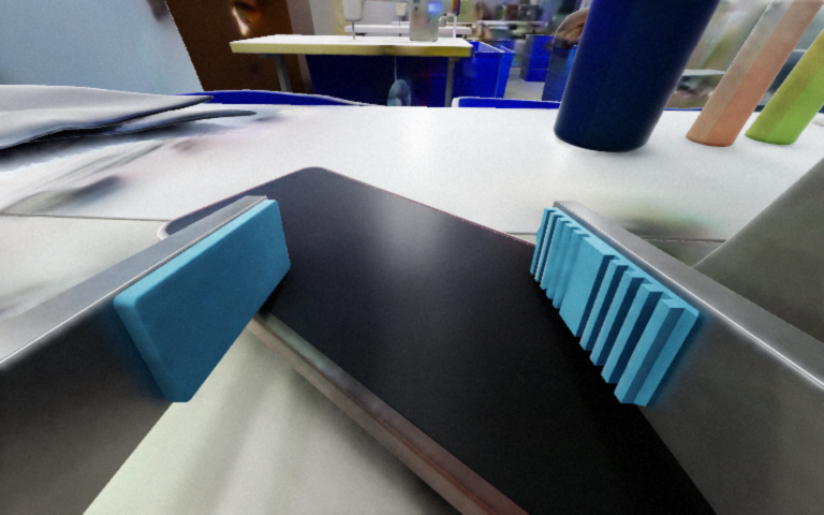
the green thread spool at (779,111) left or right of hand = right
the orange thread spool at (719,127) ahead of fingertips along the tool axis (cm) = 16.5
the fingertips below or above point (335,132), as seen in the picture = below
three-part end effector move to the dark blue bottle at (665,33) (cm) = right by 14.5, then up by 7.0, then forward by 13.1
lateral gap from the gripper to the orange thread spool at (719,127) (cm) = right by 23.1
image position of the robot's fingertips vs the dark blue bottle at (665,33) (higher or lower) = lower
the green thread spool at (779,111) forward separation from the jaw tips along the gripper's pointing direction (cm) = 17.6
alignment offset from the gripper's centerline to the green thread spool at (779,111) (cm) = right by 28.2, then up by 2.9
